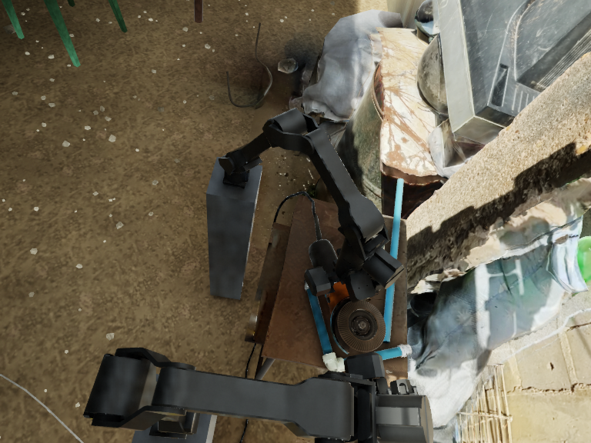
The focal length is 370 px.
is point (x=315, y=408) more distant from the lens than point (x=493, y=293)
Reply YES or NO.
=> NO
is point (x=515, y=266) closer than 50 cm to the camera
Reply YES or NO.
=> NO
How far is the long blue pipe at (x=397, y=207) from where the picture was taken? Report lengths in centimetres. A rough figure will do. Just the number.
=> 111
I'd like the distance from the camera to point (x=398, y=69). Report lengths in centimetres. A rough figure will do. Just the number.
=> 132
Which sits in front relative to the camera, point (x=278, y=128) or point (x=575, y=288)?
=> point (x=278, y=128)
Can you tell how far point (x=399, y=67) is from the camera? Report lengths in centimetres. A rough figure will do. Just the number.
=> 133
